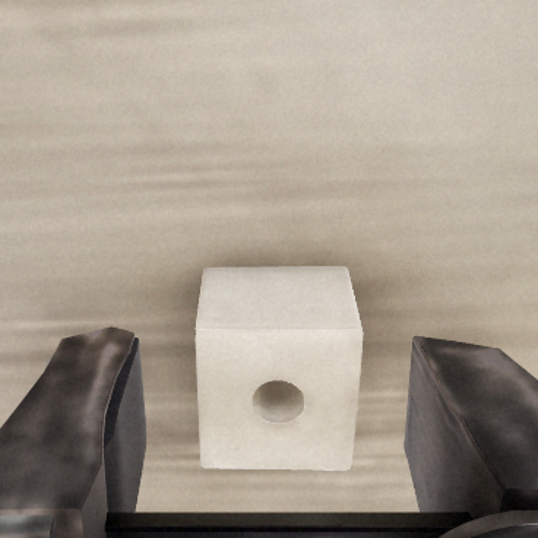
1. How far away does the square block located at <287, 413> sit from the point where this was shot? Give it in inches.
5.9 inches
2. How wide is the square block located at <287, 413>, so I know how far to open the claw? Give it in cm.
2.9 centimeters
